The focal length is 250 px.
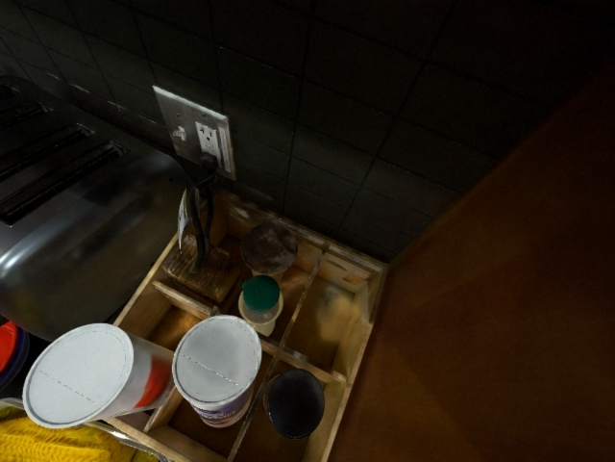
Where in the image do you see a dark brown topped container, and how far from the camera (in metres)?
(258,247), 0.370 metres

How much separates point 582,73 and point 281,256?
0.333m

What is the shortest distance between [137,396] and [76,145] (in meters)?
0.300

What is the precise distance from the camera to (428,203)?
29.1cm

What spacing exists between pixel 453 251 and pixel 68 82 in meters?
0.597

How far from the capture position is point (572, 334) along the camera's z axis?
0.336 feet

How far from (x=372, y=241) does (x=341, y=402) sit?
0.713 feet

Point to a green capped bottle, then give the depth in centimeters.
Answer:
(265, 311), 26.9 centimeters

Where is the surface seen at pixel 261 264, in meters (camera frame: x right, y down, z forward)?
(-0.066, 0.048, 0.357)

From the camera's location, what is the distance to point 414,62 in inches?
7.71

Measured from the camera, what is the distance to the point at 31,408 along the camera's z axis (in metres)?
0.193

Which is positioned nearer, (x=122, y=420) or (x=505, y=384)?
(x=505, y=384)

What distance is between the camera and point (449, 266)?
0.725 ft

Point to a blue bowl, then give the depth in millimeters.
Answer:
(15, 369), 324 millimeters

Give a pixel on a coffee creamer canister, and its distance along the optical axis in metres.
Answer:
(230,346), 0.236 metres

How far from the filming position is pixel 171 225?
15.38 inches

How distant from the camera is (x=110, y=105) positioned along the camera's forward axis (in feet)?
1.295

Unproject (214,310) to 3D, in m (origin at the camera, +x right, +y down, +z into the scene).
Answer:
(-0.120, 0.103, 0.320)

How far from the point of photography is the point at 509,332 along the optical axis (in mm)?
131

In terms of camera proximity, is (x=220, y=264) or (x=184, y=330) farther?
(x=184, y=330)

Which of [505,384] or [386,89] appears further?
[386,89]
